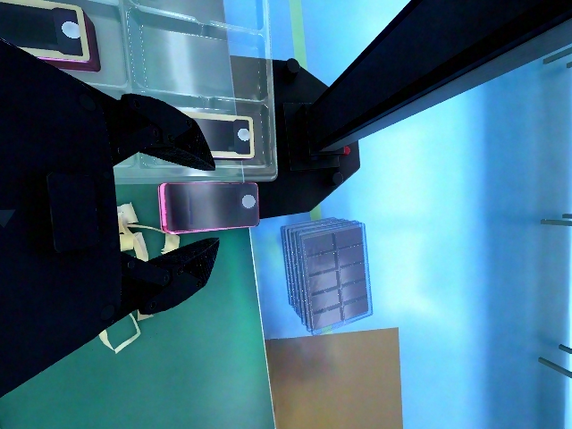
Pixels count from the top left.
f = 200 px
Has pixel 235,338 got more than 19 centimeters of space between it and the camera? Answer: Yes.
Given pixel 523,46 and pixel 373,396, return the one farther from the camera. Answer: Pixel 373,396.
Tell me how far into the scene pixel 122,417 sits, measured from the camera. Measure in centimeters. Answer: Around 24.5 centimeters.
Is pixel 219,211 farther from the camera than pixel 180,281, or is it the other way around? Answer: Pixel 219,211.
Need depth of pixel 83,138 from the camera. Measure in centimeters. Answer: Around 6.0 centimeters.
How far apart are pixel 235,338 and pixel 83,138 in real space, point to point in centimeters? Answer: Around 29.8 centimeters.
